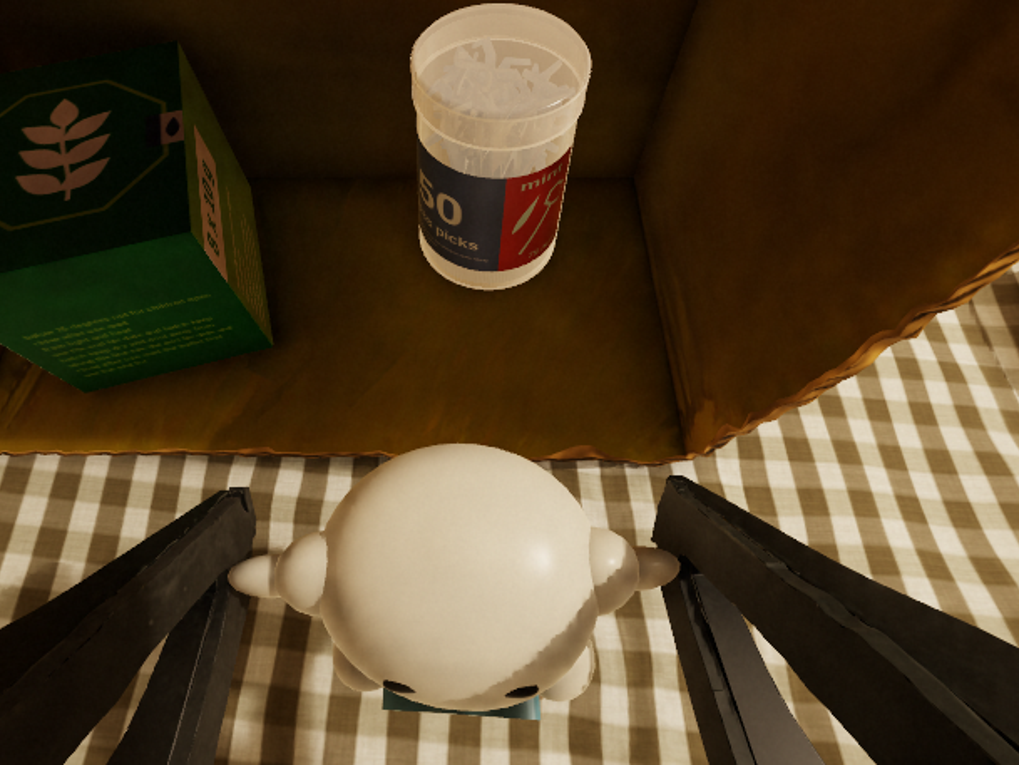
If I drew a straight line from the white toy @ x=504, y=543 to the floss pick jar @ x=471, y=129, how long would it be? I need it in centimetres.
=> 13.1 cm
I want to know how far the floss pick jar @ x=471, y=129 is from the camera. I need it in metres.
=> 0.162 m
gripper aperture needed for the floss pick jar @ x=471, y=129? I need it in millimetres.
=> 54 mm
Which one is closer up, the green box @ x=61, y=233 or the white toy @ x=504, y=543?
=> the white toy
